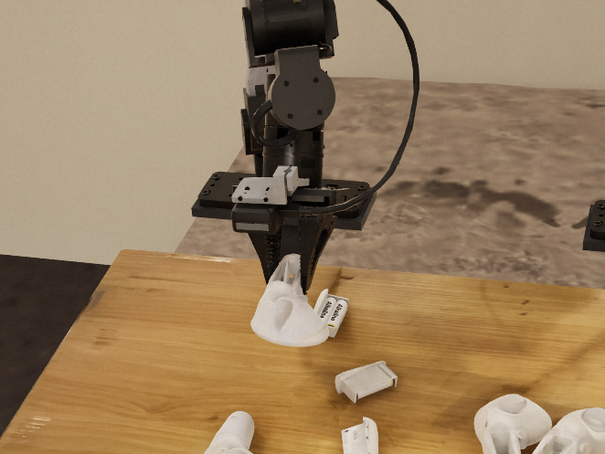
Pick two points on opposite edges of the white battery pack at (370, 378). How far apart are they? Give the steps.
Actual size: about 5.6 cm
Edges: (337, 391), (391, 370)
Apparent size = sqrt((391 - 337)^2 + (391 - 370)^2) = 58 px
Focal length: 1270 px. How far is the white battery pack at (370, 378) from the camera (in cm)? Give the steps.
Distance from the camera = focal length * actual size / apparent size = 1270 * 5.6 / 58 = 122.6 cm
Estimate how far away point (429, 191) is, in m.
1.925
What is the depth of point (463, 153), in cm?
201.0
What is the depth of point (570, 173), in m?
1.931
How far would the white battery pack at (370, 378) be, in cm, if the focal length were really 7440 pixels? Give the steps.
Distance from the camera = focal length * actual size / apparent size = 7440 * 5.6 / 58 = 718.3 cm
